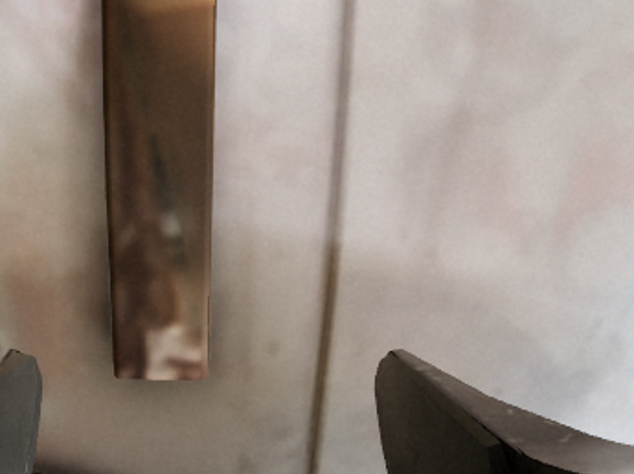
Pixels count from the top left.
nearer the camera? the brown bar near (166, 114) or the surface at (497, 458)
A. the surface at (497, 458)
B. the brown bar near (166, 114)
A.
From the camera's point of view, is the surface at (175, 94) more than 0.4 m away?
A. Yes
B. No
B.
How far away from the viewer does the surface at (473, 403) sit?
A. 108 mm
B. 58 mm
A.
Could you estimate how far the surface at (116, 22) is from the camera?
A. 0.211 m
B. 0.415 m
A.
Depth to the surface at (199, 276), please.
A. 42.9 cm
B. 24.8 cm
B.
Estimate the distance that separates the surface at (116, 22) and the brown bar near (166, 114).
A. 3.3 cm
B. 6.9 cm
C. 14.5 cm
A.
